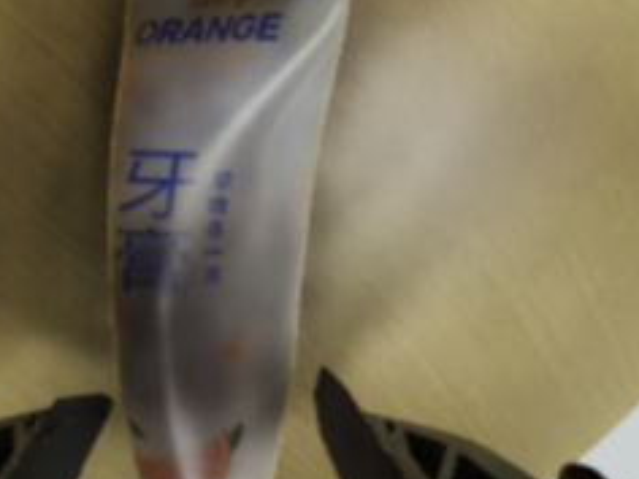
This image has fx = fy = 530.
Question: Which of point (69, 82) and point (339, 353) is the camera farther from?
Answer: Point (339, 353).

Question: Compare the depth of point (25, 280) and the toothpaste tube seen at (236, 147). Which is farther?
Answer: Point (25, 280).

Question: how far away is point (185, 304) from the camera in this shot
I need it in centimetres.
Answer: Approximately 9.9 centimeters.

